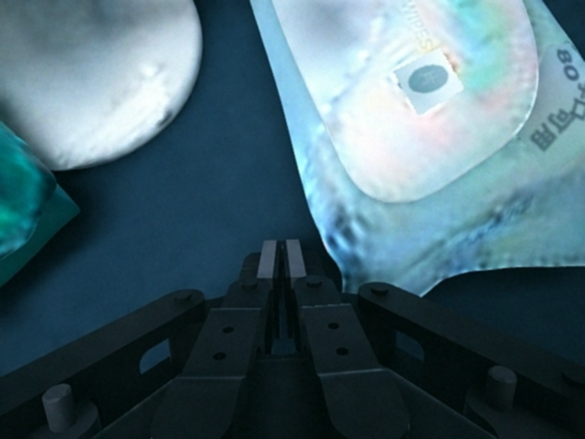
- please estimate depth for the spot at x=450, y=229
[mm] Number only.
= 125
- Is the spot at x=351, y=40 nearer to the camera than the spot at x=111, y=19, or the other way round?
= spot at x=351, y=40
- I need to know: is the spot at x=116, y=334 over 220mm from the camera?
= No
- does the spot at x=324, y=11 sit further than 90mm away from the lens
= Yes
- I want to know how far the spot at x=341, y=50 is from the camera. [mm] Number only.
= 138
- The spot at x=450, y=229 from the spot at x=312, y=58, distance in mm? Number only.
= 75
